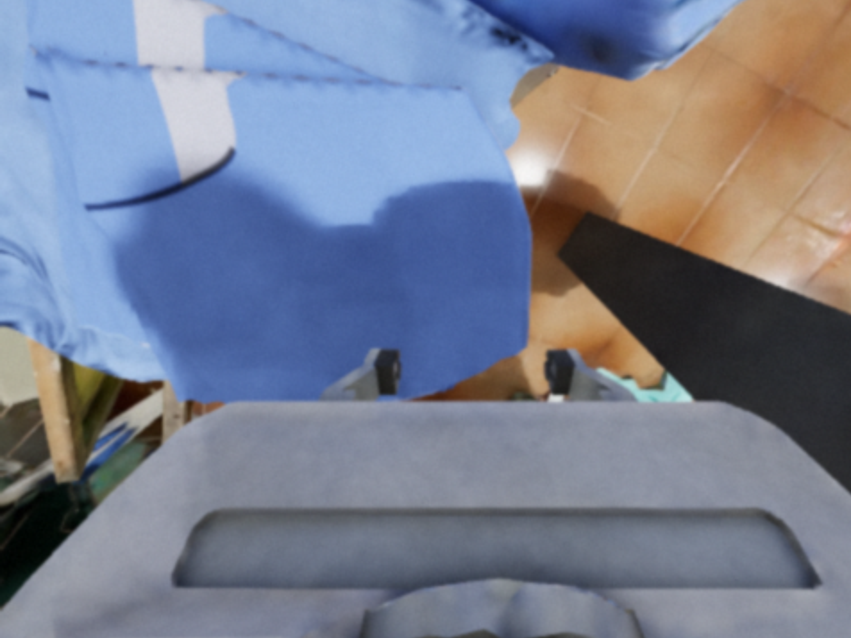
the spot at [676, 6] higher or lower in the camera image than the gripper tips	higher
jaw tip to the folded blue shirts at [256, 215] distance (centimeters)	22
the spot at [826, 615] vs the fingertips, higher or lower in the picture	lower
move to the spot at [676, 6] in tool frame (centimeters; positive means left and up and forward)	-10, 17, 7
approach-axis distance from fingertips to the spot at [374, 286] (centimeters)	11
